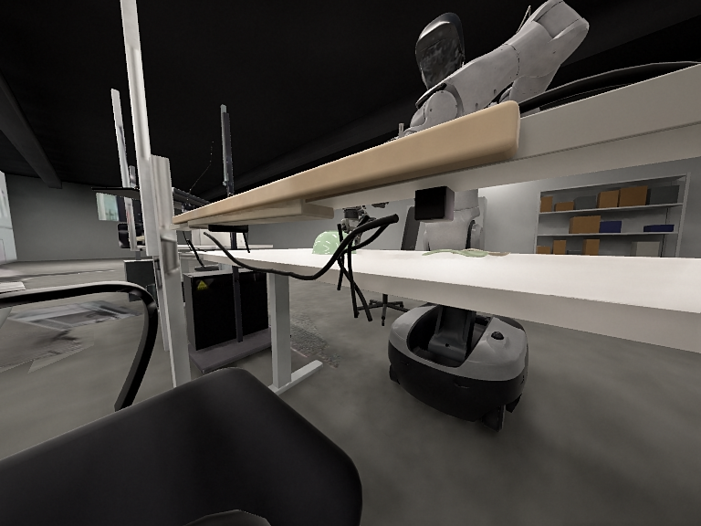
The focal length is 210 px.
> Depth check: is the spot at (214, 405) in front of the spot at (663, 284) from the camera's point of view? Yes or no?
No.
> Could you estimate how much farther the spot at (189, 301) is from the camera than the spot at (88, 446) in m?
1.011 m.
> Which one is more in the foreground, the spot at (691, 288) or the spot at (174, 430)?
The spot at (691, 288).
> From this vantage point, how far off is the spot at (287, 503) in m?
0.246 m.
